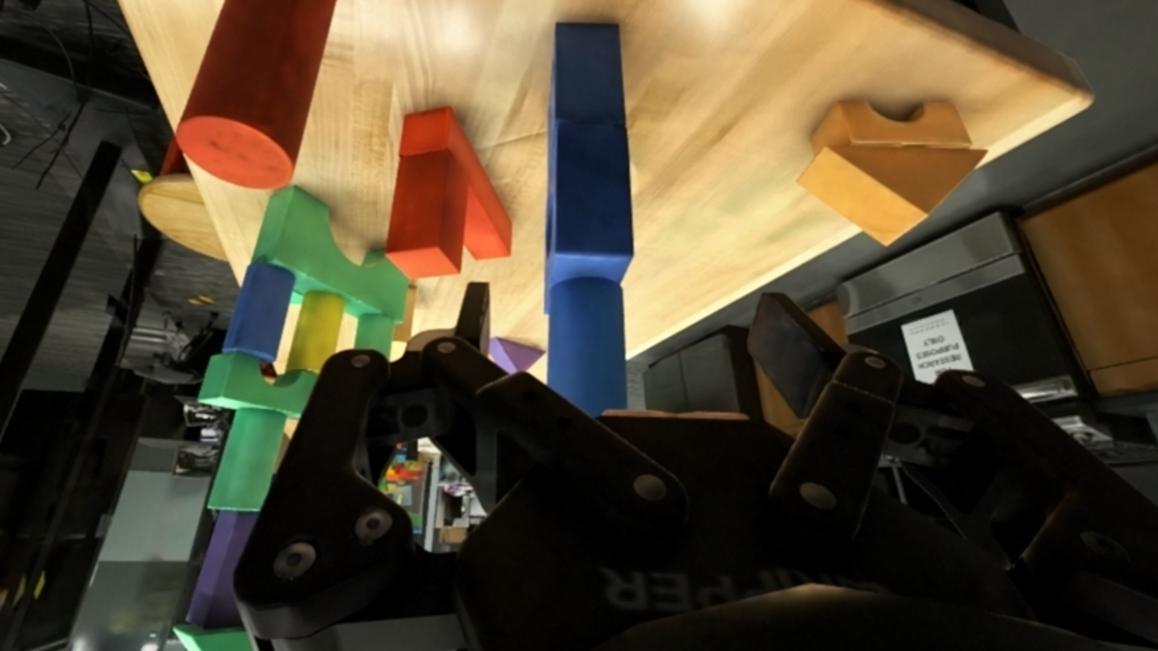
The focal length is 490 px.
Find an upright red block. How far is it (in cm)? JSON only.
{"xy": [437, 176], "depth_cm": 32.1}
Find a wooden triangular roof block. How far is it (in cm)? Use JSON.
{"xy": [919, 187], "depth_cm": 30.0}
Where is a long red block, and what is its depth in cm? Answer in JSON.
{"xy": [479, 241], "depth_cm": 43.4}
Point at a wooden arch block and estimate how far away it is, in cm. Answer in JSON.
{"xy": [846, 125], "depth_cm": 31.8}
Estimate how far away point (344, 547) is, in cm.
6.8
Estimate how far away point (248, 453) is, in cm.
37.4
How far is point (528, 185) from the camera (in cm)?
42.2
